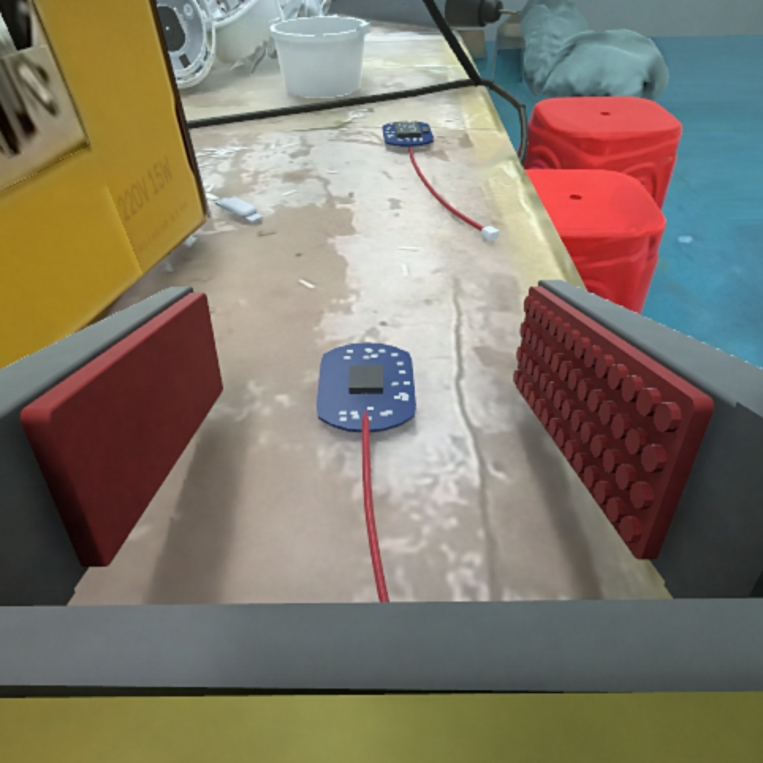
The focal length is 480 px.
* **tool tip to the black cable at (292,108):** 8.7 in
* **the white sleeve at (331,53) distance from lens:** 10.2 in
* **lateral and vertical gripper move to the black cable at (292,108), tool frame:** 1.6 in left, 2.4 in up
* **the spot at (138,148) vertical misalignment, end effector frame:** 1.4 in up
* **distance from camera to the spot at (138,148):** 5.1 in
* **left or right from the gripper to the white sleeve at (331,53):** Left
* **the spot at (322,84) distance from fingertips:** 9.7 in
